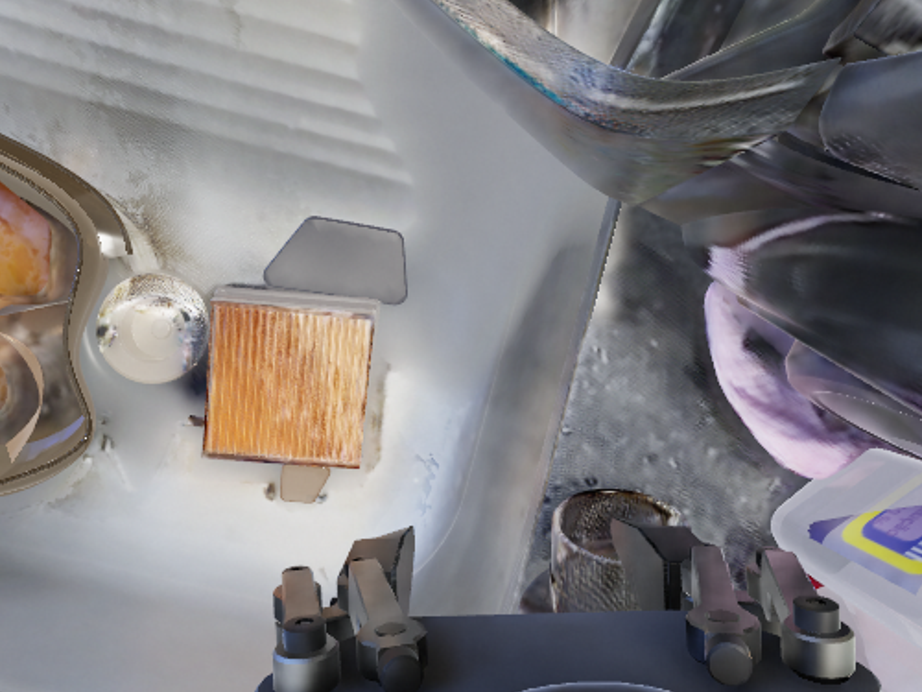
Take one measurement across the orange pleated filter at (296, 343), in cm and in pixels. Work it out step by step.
Physical size ≈ 16.9 cm
Endpoints: (263, 462), (331, 218)
Size in the image = √((331 − 263)² + (462 − 218)²) = 253 px
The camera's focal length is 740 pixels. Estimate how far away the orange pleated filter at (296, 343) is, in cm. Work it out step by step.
Depth = focal length × physical size / size in the image = 740 × 16.9 / 253 = 49.4 cm
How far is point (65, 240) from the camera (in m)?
0.51
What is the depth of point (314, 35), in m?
0.41
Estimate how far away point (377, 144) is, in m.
0.47
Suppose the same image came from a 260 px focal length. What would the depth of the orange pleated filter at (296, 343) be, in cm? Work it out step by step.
Depth = focal length × physical size / size in the image = 260 × 16.9 / 253 = 17.4 cm
